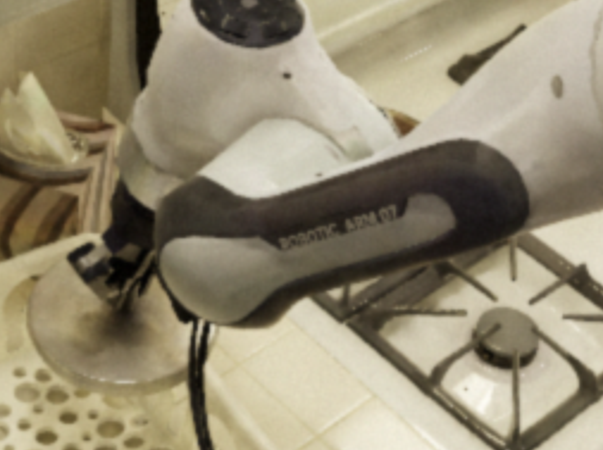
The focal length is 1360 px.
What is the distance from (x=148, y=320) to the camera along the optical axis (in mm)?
1095

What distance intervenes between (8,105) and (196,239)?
0.532 metres

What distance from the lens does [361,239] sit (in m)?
0.717

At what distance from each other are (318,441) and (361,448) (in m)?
0.041

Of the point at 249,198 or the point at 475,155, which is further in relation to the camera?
the point at 249,198

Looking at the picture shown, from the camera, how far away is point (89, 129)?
1.331m

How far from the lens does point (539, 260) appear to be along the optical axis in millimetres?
1489

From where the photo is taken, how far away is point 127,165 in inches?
36.23

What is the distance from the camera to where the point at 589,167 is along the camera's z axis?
0.655m

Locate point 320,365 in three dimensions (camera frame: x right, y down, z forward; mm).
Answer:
(19, 138, 1329)

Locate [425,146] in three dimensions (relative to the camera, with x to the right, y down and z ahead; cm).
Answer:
(6.2, -3.9, 68.4)

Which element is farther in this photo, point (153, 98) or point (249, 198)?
point (153, 98)

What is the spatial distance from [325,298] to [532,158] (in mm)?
748

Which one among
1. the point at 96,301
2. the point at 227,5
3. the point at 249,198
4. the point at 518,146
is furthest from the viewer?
the point at 96,301

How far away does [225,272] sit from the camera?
0.772 meters

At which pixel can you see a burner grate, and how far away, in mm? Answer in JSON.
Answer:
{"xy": [489, 436], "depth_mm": 1288}

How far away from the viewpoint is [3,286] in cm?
120.7

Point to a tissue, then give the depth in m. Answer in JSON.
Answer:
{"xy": [29, 136], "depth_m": 1.266}

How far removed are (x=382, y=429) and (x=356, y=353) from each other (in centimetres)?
10.3
